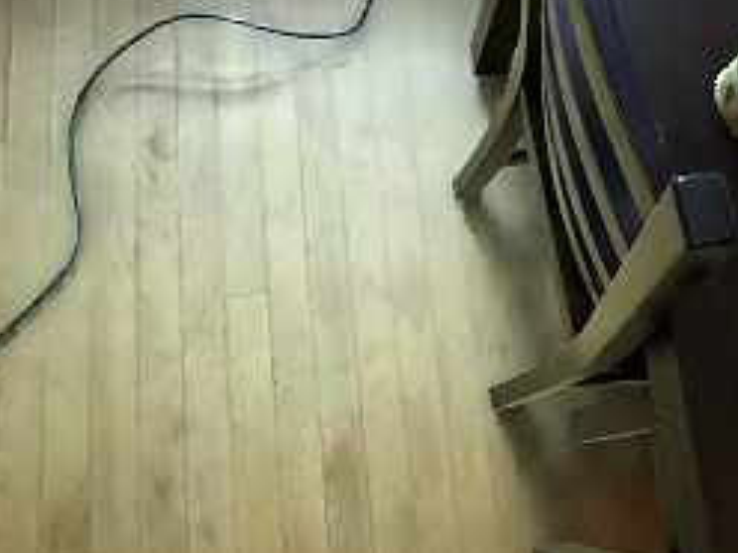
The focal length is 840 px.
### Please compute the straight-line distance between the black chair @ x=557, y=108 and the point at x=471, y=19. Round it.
about 89 cm

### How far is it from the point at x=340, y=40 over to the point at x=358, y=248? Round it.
about 39 cm

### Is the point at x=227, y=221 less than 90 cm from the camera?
no

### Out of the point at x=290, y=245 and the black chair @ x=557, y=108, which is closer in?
the black chair @ x=557, y=108

